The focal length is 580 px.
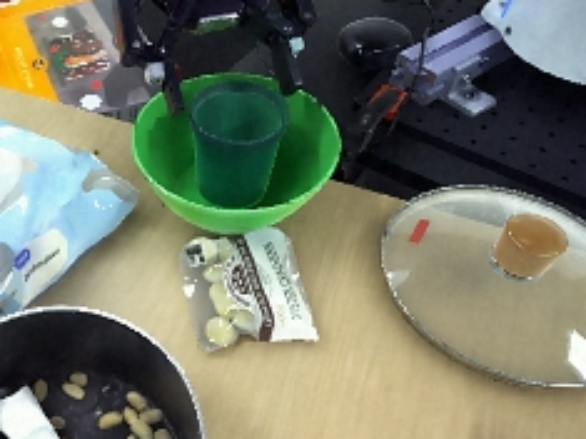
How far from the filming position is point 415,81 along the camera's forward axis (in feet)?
1.958

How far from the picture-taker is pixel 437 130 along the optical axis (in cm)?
61.1

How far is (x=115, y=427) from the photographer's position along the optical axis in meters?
0.355

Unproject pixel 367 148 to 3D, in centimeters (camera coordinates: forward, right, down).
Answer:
(60.0, 6.2, -6.9)

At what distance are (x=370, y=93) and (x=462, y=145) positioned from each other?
10.2 cm

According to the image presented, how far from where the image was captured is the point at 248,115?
48.5cm

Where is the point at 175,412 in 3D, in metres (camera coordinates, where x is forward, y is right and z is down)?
(0.352, -0.073, 0.118)

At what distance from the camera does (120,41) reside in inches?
15.70

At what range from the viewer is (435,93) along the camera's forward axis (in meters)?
0.626

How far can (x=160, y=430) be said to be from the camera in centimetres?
35.8

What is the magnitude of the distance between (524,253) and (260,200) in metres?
0.185

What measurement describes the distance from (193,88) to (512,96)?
33.3cm

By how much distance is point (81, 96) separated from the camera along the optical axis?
775mm

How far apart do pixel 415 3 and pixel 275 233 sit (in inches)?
17.24
